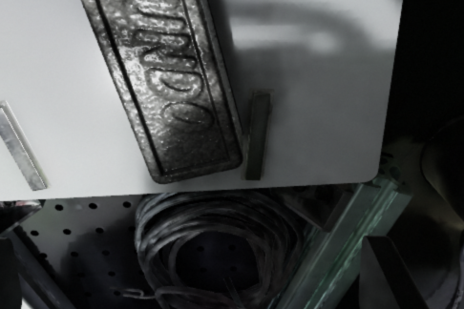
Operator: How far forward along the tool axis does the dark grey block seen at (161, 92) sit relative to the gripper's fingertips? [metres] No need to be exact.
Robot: Estimated 0.12 metres.
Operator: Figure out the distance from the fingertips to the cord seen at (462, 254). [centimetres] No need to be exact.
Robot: Close to 34 centimetres.
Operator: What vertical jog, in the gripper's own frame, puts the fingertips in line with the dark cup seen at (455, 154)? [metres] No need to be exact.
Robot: Move the gripper 0.05 metres down.
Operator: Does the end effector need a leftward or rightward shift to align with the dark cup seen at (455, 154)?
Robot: Hmm, right.
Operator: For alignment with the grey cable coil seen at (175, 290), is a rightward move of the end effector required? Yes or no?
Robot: no
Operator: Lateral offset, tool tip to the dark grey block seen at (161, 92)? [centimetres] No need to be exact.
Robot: I'd say 2 centimetres left.
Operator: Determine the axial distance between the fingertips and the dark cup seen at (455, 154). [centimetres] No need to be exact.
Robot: It's 20 centimetres.
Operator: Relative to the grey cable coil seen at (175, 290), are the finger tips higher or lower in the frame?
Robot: The finger tips are higher in the frame.
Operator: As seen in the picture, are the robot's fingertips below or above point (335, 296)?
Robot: In the picture, the robot's fingertips are above point (335, 296).
